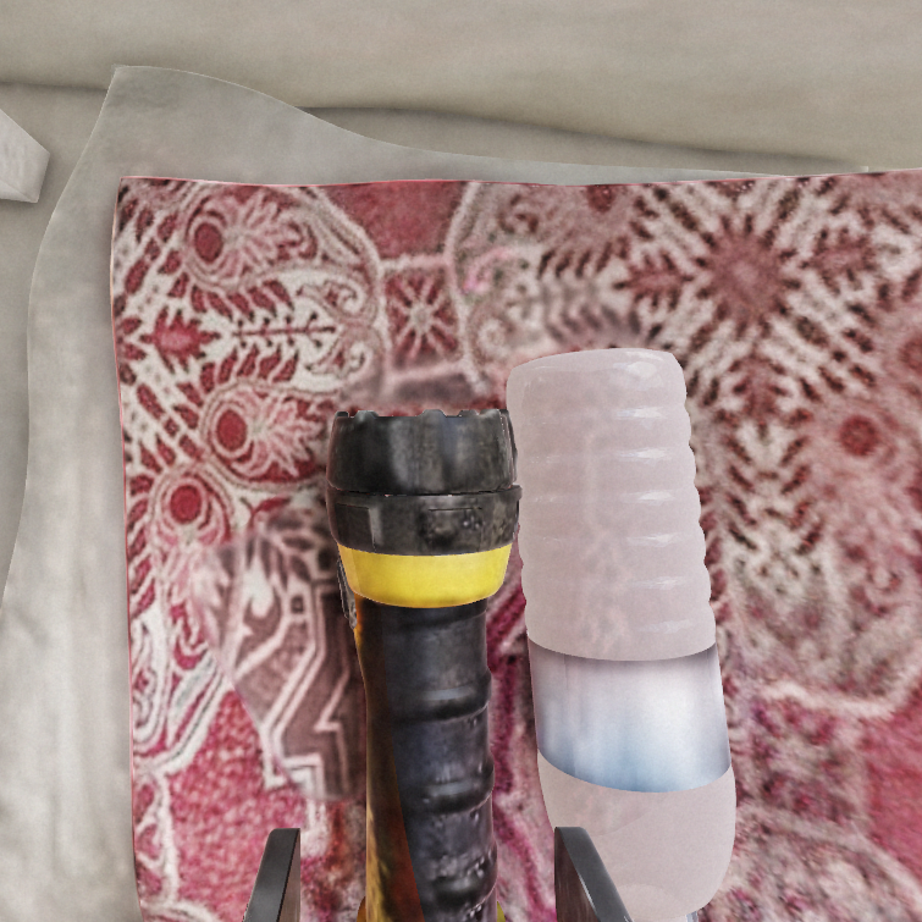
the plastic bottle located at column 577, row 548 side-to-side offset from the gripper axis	5 cm to the right
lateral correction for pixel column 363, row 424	left
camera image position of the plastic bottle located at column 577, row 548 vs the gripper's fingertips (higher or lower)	higher
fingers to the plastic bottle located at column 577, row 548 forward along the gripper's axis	5 cm
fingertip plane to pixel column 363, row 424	5 cm
